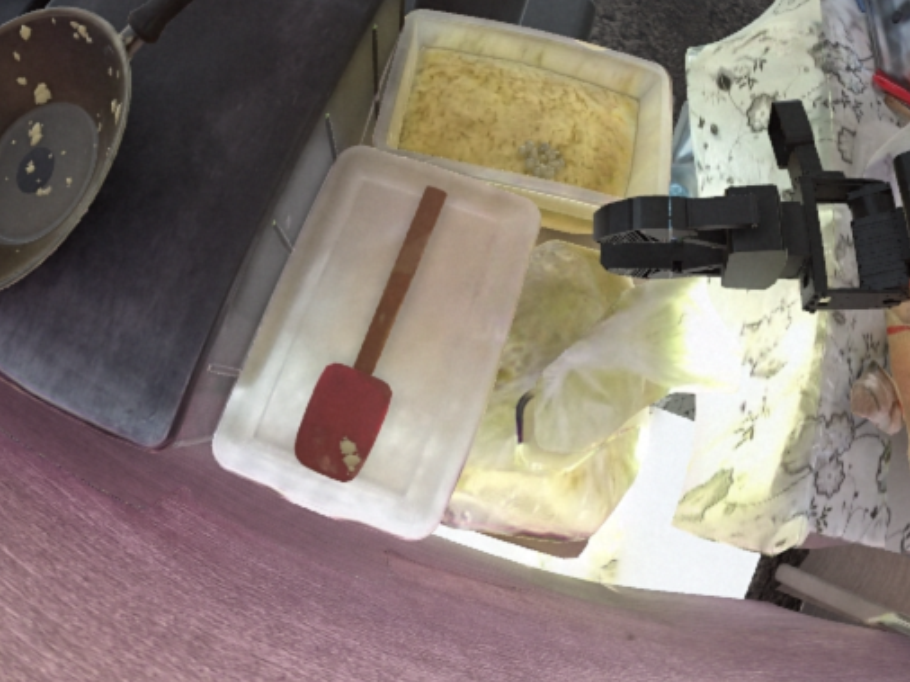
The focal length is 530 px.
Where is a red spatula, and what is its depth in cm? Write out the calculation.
Position in the image: (344, 394)
Edges: (319, 473), (441, 189)
Apparent size = sqrt((441 - 319)**2 + (473 - 189)**2) = 309 px
Actual size ~ 25.9 cm
Distance = focal length * actual size / apparent size = 530 * 25.9 / 309 = 44.4 cm
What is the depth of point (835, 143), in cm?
47.3
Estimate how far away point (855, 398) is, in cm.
37.8
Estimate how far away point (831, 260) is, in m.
0.435
